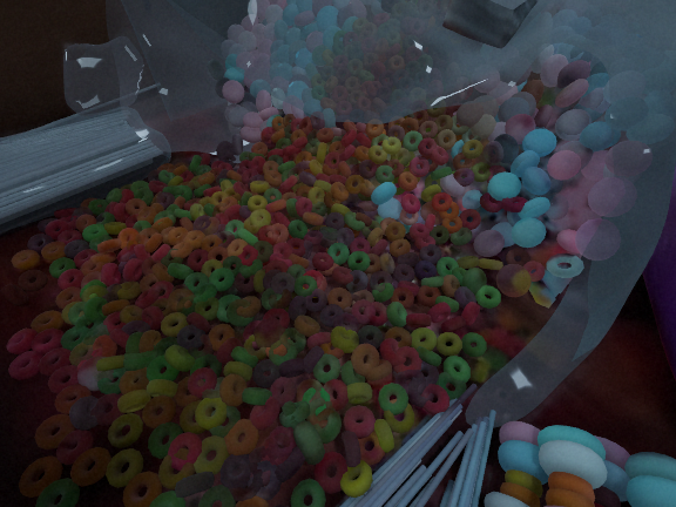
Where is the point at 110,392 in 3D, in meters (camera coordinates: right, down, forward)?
(-0.134, 0.082, 0.200)

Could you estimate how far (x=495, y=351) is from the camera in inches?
9.08

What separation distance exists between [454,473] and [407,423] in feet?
0.11

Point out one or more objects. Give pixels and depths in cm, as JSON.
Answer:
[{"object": "yellow ring", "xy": [115, 478], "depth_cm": 16.9}, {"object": "marshmallow skewer", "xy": [580, 472], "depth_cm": 14.8}]

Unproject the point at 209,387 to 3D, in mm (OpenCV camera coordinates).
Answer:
(-75, 79, 199)

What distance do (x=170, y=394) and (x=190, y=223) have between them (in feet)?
0.47

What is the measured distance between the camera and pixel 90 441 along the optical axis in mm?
183

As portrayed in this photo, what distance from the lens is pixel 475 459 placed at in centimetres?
17.8

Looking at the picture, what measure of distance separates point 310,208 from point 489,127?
0.17 m

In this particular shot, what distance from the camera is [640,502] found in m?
0.14

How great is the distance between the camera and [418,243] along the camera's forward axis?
288 millimetres

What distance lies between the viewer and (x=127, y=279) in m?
0.26

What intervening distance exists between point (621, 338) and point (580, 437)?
0.409 ft

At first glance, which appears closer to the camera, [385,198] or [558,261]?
[558,261]

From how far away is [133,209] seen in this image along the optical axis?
12.01 inches

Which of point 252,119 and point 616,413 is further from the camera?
point 252,119

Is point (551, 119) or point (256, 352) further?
point (551, 119)

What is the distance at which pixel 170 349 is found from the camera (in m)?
0.21
